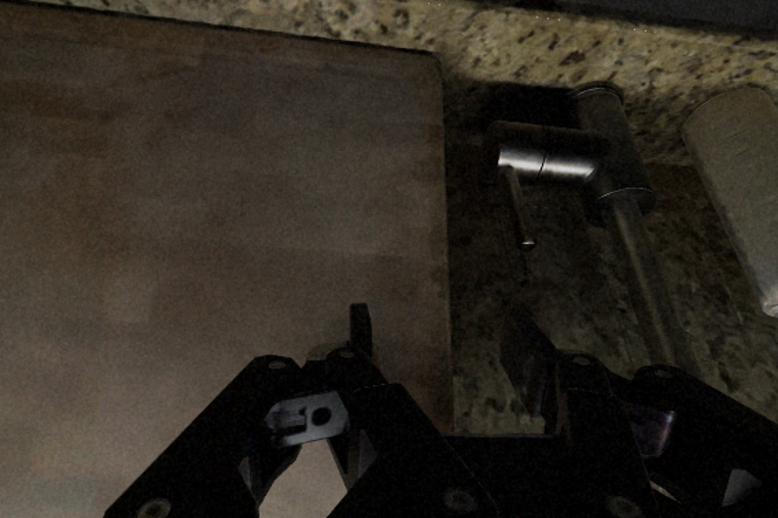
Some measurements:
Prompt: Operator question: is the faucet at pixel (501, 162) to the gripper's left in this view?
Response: no

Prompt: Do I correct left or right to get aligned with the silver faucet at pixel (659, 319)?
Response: right

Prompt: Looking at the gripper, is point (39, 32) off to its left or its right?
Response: left

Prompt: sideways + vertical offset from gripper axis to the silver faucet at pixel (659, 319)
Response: right by 15.5 cm, then down by 4.4 cm

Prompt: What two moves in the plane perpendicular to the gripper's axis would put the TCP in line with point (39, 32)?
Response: left by 23.7 cm, then up by 12.5 cm

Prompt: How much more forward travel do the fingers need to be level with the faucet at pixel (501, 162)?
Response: 18.1 cm

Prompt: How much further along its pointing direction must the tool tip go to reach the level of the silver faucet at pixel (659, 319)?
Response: 9.8 cm

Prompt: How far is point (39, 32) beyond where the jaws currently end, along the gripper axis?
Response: 18.7 cm

